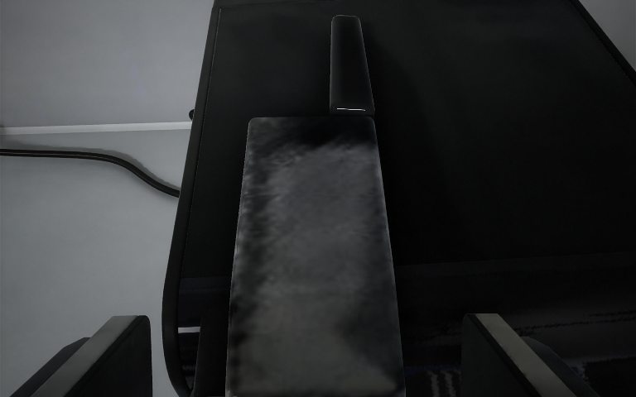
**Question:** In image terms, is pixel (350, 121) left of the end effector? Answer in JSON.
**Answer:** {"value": false}

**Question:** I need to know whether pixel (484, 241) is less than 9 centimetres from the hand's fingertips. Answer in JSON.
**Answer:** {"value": true}

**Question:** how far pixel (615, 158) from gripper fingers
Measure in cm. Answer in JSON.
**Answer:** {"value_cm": 12.0}

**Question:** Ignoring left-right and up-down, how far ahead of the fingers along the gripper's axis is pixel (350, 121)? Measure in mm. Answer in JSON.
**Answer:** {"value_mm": 61}

